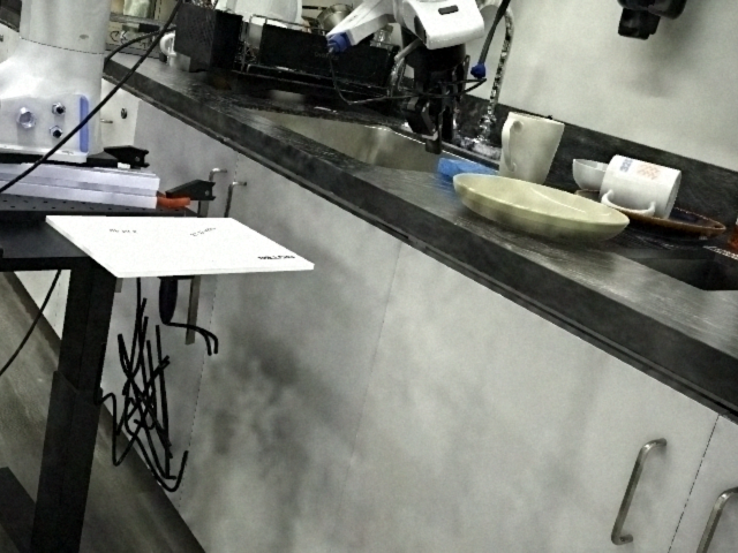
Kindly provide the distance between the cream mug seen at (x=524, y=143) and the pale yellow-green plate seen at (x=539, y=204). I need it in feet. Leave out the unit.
0.7
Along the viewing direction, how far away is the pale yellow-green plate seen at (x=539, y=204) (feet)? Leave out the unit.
3.8
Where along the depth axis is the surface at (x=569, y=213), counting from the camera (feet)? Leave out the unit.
3.7
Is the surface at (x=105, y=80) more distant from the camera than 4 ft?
yes
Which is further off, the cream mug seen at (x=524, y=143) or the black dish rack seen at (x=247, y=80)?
black dish rack
